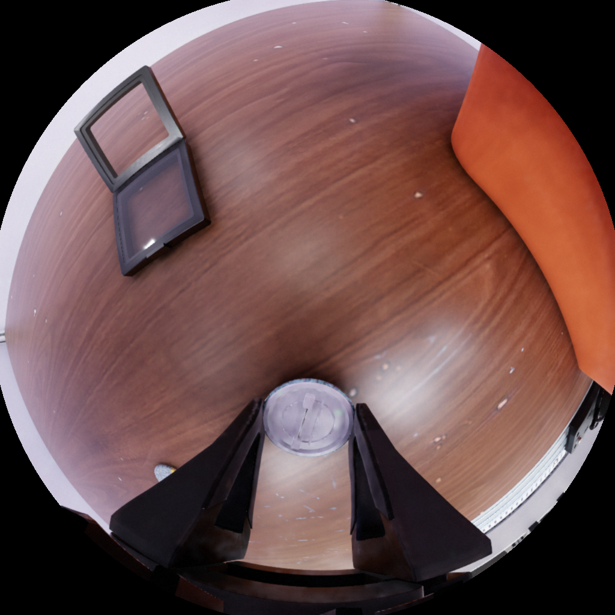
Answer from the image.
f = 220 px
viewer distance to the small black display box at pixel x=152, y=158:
95 mm
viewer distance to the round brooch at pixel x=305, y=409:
90 mm
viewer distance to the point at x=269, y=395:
89 mm
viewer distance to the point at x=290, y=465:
113 mm
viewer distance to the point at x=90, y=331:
114 mm
